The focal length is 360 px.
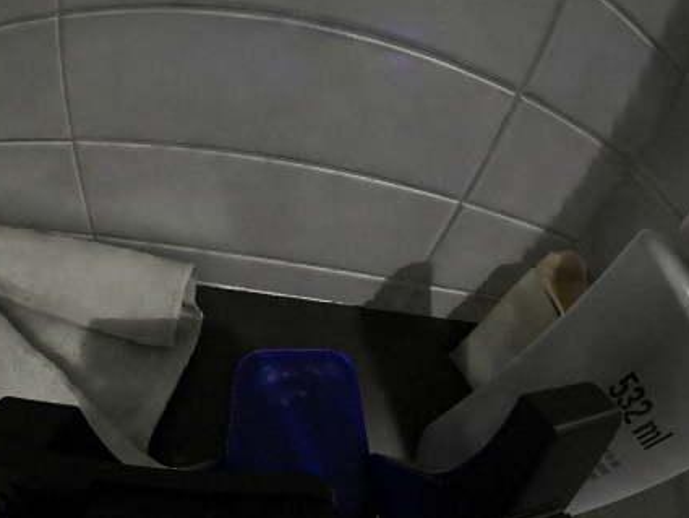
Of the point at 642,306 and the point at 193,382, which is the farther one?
the point at 193,382

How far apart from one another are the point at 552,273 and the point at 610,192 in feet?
0.25

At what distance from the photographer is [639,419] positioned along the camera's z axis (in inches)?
3.17

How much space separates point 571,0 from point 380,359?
24.8cm

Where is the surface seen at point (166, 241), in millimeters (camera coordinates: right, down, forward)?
(-115, -13, 213)

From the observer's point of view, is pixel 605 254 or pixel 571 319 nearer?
pixel 571 319

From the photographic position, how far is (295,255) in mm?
232

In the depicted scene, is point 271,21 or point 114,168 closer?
point 271,21

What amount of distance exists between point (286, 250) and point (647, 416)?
209mm

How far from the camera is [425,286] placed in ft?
0.87

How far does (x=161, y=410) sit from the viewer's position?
0.16m

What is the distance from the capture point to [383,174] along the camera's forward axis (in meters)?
0.19

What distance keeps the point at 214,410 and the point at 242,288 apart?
0.09 meters

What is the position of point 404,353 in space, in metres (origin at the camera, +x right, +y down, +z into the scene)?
(0.045, 0.068, 0.255)

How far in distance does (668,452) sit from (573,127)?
0.17 metres

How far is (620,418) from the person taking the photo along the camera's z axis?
1.82 inches

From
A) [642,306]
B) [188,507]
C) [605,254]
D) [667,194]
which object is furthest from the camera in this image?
[605,254]

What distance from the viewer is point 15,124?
134 millimetres

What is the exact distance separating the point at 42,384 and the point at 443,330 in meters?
0.28

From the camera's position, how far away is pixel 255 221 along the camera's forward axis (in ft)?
0.69

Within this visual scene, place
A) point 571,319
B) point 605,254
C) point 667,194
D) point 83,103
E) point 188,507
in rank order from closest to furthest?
point 188,507 < point 571,319 < point 83,103 < point 667,194 < point 605,254

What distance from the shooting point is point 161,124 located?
0.16 metres

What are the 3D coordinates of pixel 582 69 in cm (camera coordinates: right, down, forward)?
(13.0, -10.2, 14.6)
